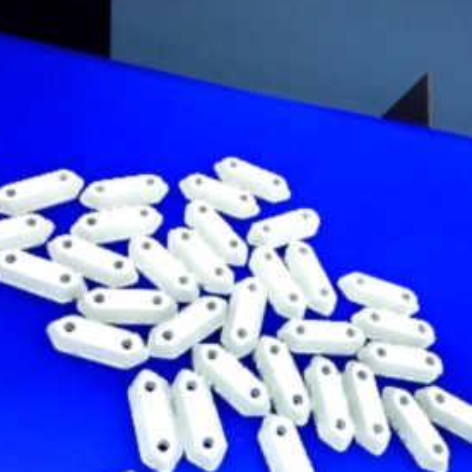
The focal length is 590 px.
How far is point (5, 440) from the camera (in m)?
0.169
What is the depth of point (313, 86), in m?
1.453
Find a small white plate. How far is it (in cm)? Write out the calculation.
Position in the image: (399, 399)
Opposite edges: (401, 439), (428, 420)
Apparent size = √((428 - 401)² + (439 - 420)²) = 33 px
Actual size ≈ 1.1 cm
Depth = focal length × actual size / apparent size = 590 × 1.1 / 33 = 19.7 cm
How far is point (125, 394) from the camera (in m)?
0.185
